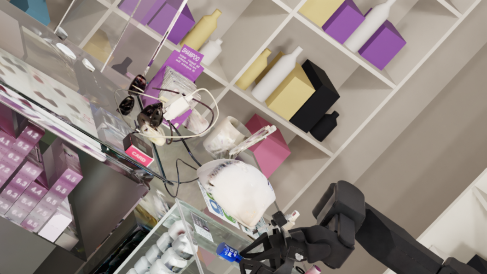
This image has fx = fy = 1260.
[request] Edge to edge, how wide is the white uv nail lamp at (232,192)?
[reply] About 0.6 feet.
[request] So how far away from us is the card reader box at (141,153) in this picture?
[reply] 9.7 feet, roughly.
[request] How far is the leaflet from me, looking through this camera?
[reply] 10.2 feet, roughly.
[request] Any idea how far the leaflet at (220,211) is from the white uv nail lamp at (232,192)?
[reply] They're about 0.2 feet apart.
